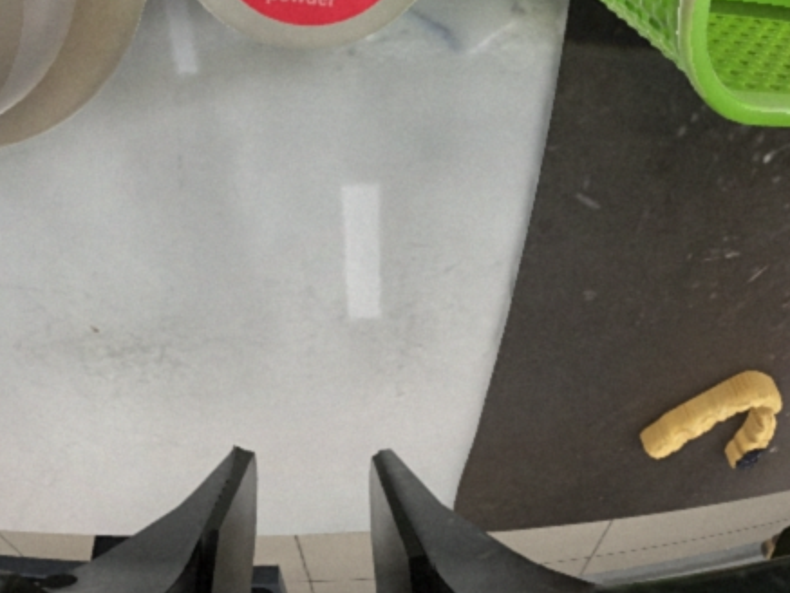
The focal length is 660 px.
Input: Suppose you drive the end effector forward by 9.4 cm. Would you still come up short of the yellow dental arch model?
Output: nope
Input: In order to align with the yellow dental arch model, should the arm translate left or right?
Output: Right, judging by the image.
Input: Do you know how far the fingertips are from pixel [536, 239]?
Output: About 8.9 cm from pixel [536, 239].
